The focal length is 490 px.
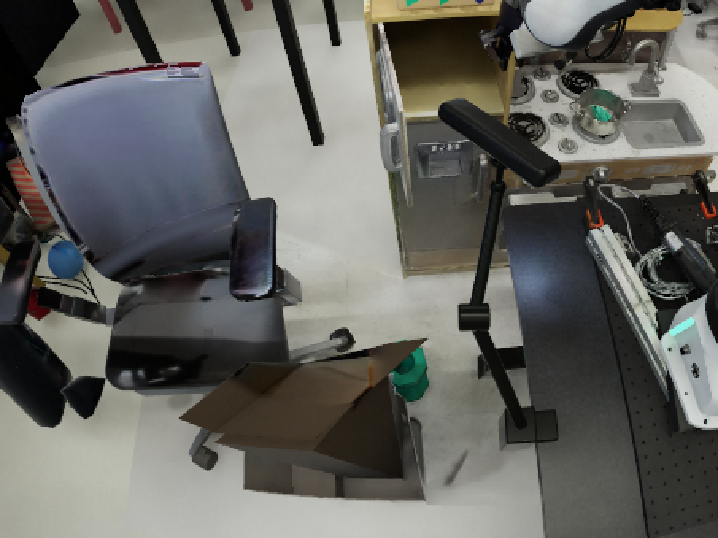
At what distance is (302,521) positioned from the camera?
4.372 ft

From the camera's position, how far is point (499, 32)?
25.61 inches

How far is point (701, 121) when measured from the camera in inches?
43.61

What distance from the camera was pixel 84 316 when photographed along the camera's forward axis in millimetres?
1148

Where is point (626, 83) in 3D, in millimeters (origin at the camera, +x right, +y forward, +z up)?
(781, 1212, 530)

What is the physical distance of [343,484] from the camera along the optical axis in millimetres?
1368

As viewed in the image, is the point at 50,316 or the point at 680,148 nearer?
the point at 680,148

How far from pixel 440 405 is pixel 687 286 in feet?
2.84

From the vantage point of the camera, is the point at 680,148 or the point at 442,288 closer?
the point at 680,148

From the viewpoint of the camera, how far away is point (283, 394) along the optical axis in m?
0.97

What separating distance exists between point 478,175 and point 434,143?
0.478 ft

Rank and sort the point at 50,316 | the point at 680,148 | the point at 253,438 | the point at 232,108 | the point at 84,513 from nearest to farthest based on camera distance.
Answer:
the point at 253,438 → the point at 680,148 → the point at 84,513 → the point at 50,316 → the point at 232,108

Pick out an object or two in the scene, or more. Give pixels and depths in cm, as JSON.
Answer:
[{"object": "black handheld controller", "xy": [701, 269], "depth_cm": 71.2}, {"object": "silver pot", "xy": [609, 102], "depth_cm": 112.5}, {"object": "door", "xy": [399, 162], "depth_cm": 83.4}, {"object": "grey cable", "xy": [664, 289], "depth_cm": 74.6}, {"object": "cardboard box", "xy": [320, 432], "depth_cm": 92.6}]

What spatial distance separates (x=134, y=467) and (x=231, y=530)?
0.40 meters

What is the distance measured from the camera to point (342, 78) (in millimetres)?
2206

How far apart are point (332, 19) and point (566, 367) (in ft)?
6.75

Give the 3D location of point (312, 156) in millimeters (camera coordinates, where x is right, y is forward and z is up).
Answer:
(-197, 1989, 461)

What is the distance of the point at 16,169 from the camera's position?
1.73m
